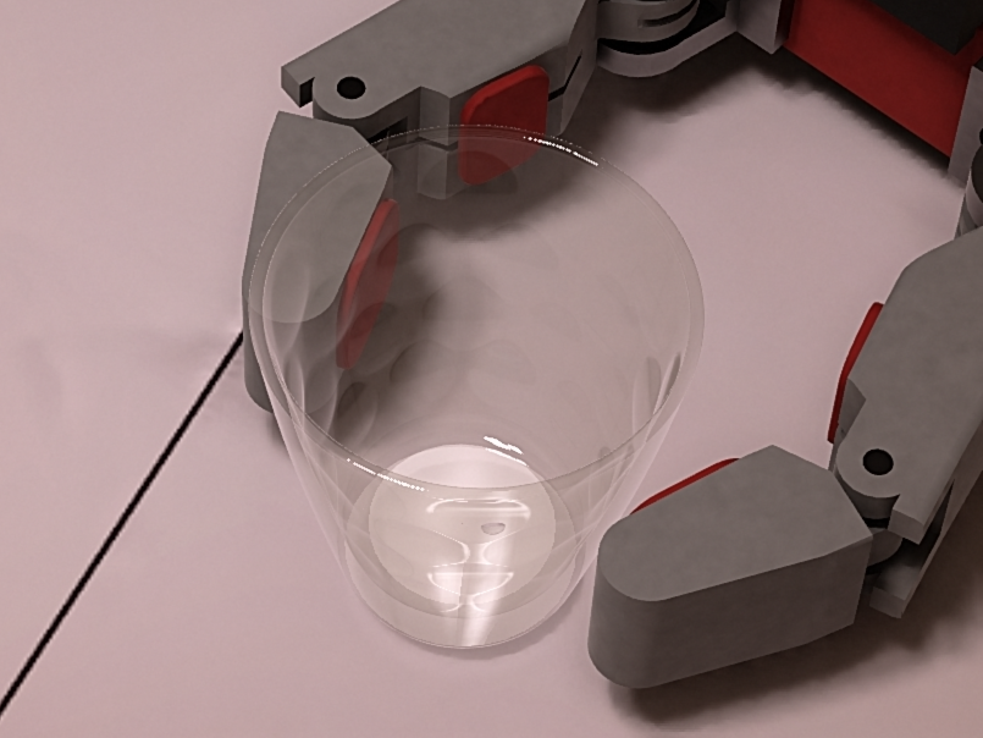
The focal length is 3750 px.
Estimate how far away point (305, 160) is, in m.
0.759
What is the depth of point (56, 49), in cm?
84.7
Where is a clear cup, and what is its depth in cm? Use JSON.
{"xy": [502, 352], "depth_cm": 75.7}
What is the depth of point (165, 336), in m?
0.802
